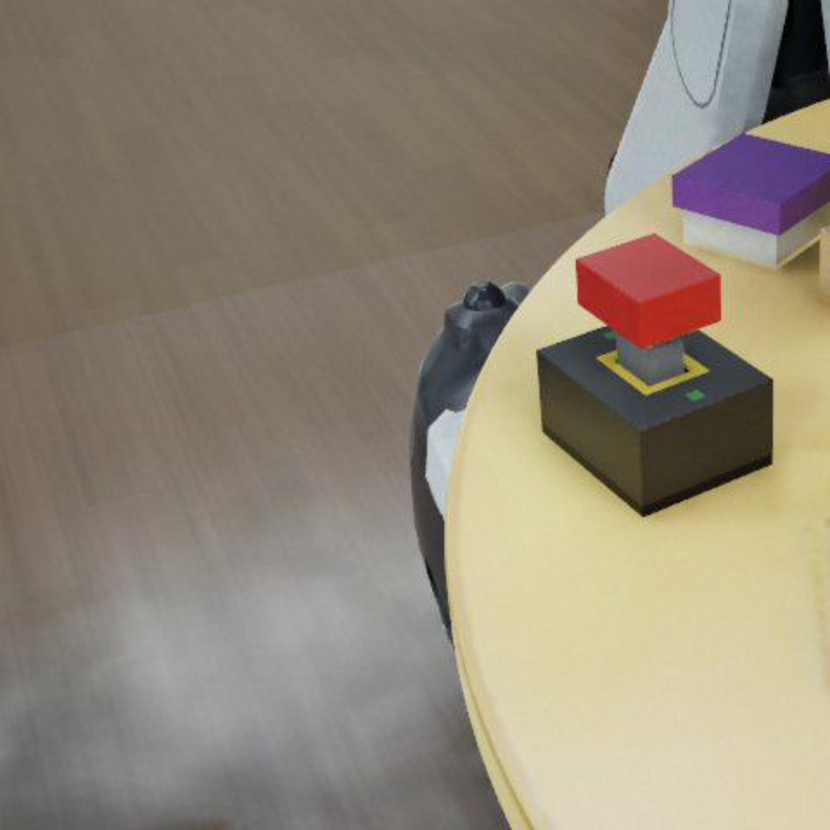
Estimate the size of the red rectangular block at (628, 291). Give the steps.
Real size: about 5.5 cm
Endpoints: (580, 257), (687, 332)
Size in the image = sqrt((687 - 580)^2 + (332 - 257)^2) = 131 px
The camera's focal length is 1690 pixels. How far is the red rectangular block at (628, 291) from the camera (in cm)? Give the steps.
Distance = focal length * real size / size in the image = 1690 * 5.5 / 131 = 71.0 cm
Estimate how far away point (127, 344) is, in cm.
239.0
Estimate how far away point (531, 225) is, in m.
2.640
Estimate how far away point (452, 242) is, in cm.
260.5
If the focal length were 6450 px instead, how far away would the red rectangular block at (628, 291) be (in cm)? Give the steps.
Distance = focal length * real size / size in the image = 6450 * 5.5 / 131 = 270.8 cm
